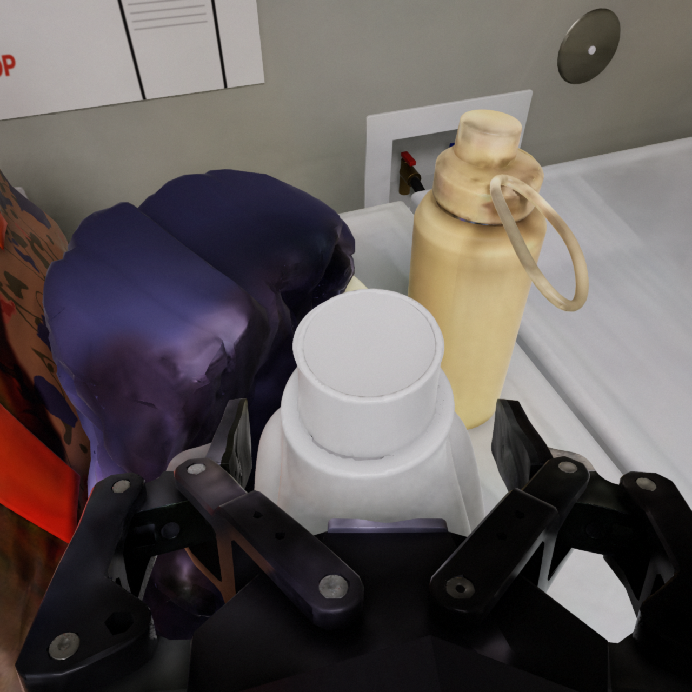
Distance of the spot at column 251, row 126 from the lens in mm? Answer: 786 mm.
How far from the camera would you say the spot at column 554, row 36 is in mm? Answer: 847 mm.
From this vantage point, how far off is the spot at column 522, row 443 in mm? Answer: 171 mm.
